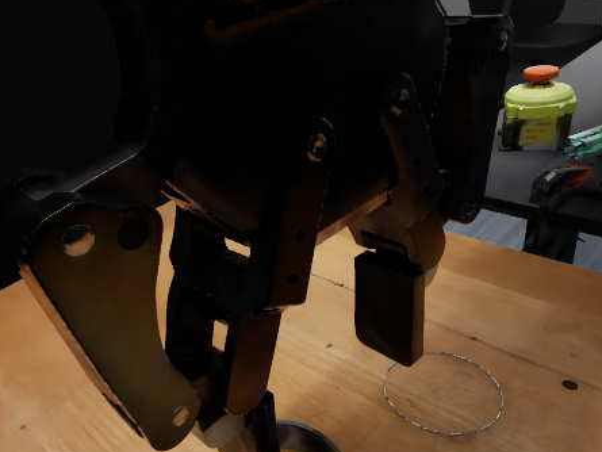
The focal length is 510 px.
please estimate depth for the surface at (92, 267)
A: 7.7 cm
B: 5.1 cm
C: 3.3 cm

A: 7.7 cm

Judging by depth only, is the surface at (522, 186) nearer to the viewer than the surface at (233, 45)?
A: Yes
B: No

B: No

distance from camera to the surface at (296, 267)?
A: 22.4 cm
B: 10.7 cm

B: 10.7 cm

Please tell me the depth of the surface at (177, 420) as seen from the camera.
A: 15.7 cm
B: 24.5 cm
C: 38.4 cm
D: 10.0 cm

D: 10.0 cm

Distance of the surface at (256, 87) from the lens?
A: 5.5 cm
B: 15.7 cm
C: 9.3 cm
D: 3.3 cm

C: 9.3 cm

